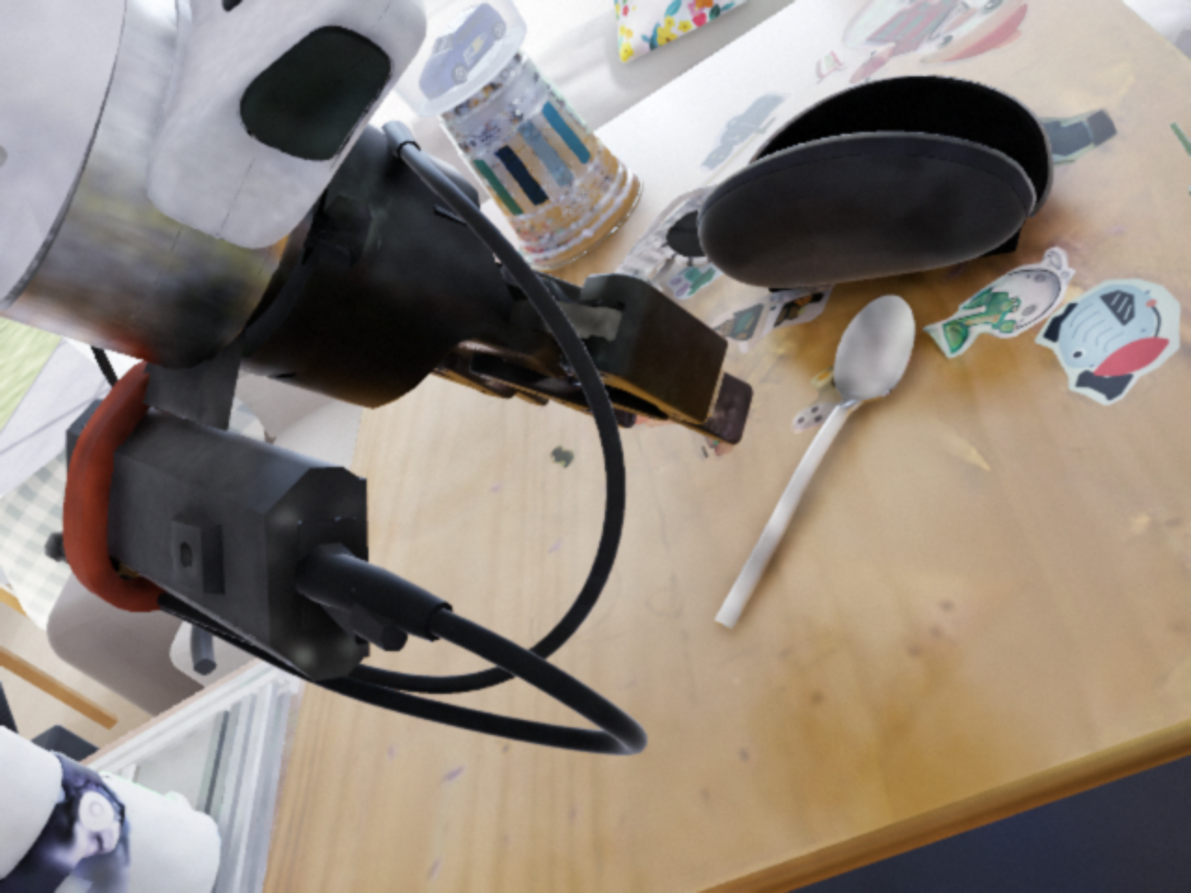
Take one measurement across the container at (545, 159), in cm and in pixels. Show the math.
Real size ≈ 7.7 cm
Endpoints: (493, 202), (587, 125)
Size in pixels = √((587 - 493)² + (202 - 125)²) = 122 px
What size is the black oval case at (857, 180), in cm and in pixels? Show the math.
Real size ≈ 15.2 cm
Endpoints: (701, 205), (1051, 151)
Size in pixels = √((1051 - 701)² + (205 - 151)²) = 354 px
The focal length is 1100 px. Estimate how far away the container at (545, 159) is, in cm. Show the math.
Depth = focal length · real size / size in pixels = 1100 · 7.7 / 122 = 69.4 cm
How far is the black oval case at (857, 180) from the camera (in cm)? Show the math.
Depth = focal length · real size / size in pixels = 1100 · 15.2 / 354 = 47.2 cm
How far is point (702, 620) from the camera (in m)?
0.442
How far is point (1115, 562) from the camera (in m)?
0.354
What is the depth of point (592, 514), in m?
0.528
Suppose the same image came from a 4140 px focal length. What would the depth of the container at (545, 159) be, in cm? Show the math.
Depth = focal length · real size / size in pixels = 4140 · 7.7 / 122 = 261.3 cm
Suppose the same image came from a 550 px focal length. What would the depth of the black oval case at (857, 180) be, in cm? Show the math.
Depth = focal length · real size / size in pixels = 550 · 15.2 / 354 = 23.6 cm
